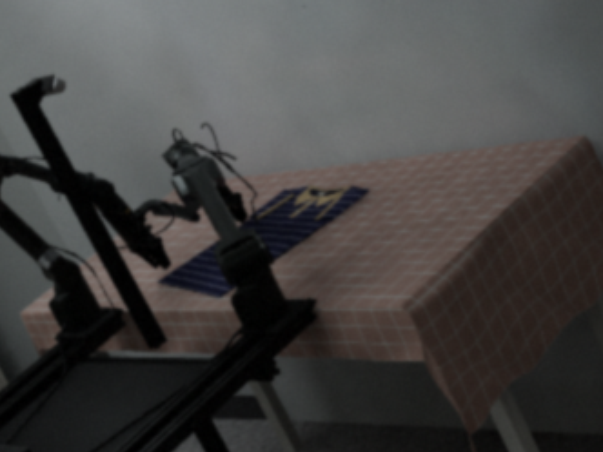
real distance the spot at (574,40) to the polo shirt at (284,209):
0.8 meters
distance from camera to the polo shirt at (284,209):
3.8 meters
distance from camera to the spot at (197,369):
3.3 meters
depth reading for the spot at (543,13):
3.3 meters
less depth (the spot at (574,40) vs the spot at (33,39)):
the spot at (574,40)
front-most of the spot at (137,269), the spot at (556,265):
the spot at (556,265)
